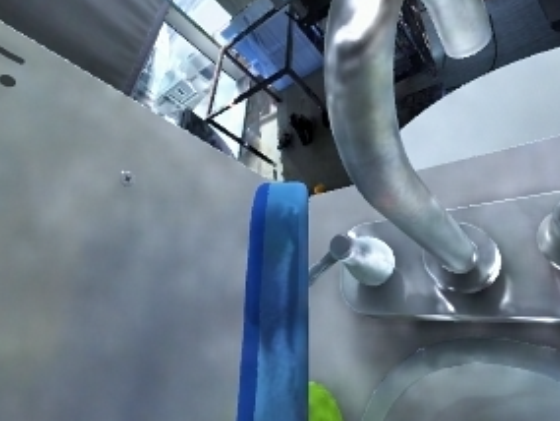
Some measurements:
How far into the scene is point (401, 390), counting from the camera?
About 18.4 cm.
Camera distance of point (2, 349)?
About 12.2 cm.
Kindly provide the distance between point (376, 378) and point (252, 333).
About 13.6 cm.
Which is at less depth: point (376, 378) or point (252, 333)?
Point (252, 333).
